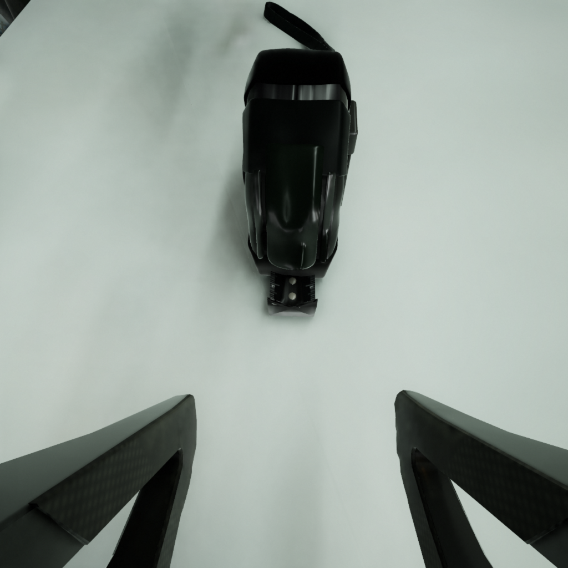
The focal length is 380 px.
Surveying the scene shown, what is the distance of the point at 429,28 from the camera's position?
0.304 metres

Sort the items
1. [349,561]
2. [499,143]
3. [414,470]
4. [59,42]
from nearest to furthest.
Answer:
1. [414,470]
2. [349,561]
3. [499,143]
4. [59,42]

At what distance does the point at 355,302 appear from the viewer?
7.57 inches

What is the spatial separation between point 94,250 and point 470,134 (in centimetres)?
24.2

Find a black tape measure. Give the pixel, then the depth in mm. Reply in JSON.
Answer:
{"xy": [318, 126], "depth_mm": 140}

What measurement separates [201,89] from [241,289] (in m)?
0.165

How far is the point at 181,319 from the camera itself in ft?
0.621

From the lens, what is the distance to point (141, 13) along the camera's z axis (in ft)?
1.048

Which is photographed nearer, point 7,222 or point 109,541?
point 109,541

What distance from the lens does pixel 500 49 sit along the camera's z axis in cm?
29.0

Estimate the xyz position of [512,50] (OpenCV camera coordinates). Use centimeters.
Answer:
(17.4, -17.8, 28.9)

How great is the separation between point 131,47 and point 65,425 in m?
0.280

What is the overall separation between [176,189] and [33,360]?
118mm

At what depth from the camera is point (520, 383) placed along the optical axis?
172mm

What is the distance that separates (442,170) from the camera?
0.765 feet

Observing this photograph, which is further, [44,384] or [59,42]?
[59,42]

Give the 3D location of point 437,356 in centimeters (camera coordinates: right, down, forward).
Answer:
(7.2, 3.4, 17.9)

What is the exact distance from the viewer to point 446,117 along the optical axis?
0.838ft
